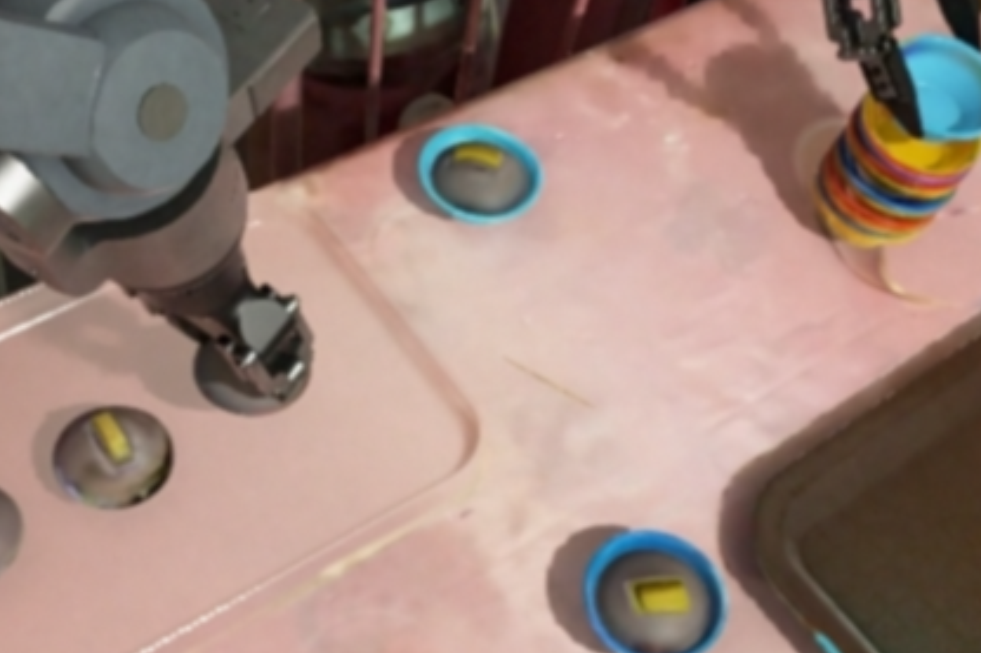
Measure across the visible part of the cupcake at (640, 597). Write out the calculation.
Physical span ≈ 7.6 cm
Edge pixels: (584, 597), (725, 597)
Span in pixels = 725 − 584 = 141 px
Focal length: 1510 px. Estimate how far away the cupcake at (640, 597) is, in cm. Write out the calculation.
Distance = focal length × physical span ÷ span in pixels = 1510 × 7.6 ÷ 141 = 81.4 cm
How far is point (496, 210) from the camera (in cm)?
92.1
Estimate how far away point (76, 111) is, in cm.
46.5
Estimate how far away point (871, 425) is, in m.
0.87
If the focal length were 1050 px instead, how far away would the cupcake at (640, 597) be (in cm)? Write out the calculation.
Distance = focal length × physical span ÷ span in pixels = 1050 × 7.6 ÷ 141 = 56.6 cm
